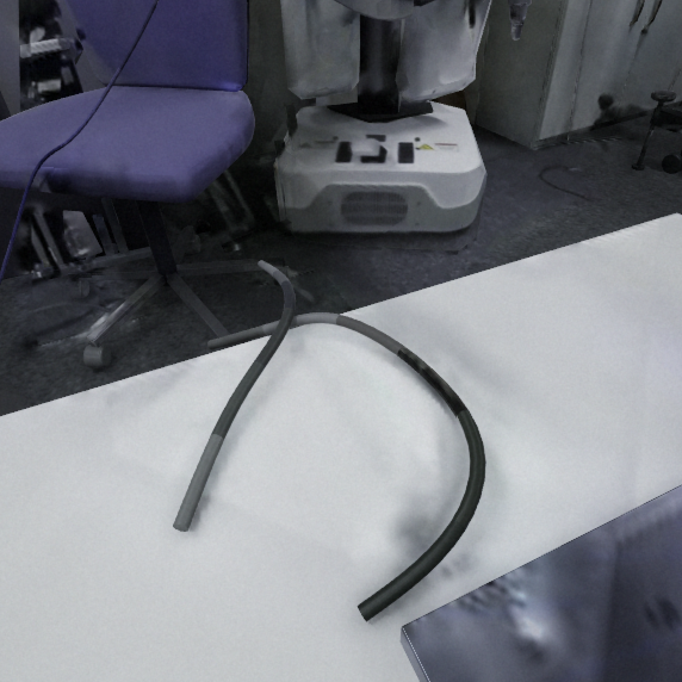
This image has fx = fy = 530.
Estimate the depth separation of the spot at pixel (86, 35) relative to the spot at pixel (181, 184). Tell me briefly.
By about 0.4 m.
Judge whether the spot at pixel (370, 333) lies more than 0.2 m away from the camera. (Y/N)
Y
the depth at the spot at pixel (167, 5)? Answer in a sentence.
The spot at pixel (167, 5) sits about 1.2 m away.
distance the spot at pixel (180, 19) and the spot at pixel (181, 184)
Tell me briefly.
About 0.5 m, straight-line.
